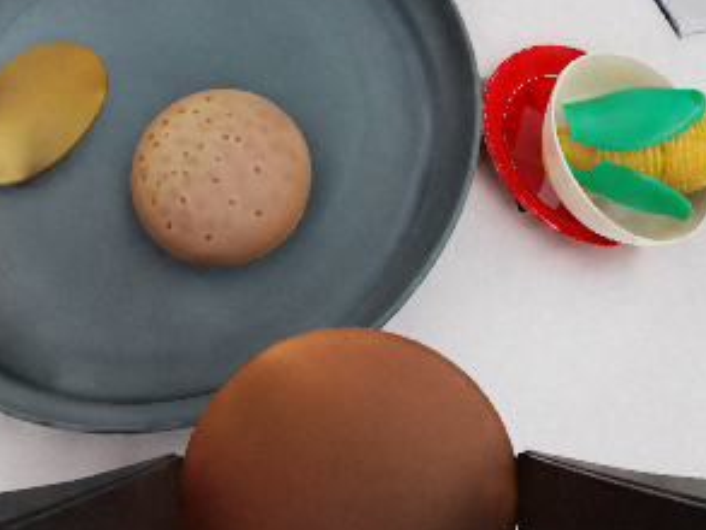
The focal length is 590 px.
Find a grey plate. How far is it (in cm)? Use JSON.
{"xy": [63, 316], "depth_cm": 19.2}
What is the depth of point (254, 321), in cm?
19.9
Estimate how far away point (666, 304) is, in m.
0.22
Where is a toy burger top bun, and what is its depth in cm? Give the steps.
Position in the image: (230, 210)
Opposite edges: (130, 178), (310, 178)
Size in pixels = 310 - 130 = 180 px
Real size ≈ 6.3 cm
Distance = focal length · real size / size in pixels = 590 · 6.3 / 180 = 20.6 cm
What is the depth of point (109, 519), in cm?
6.8
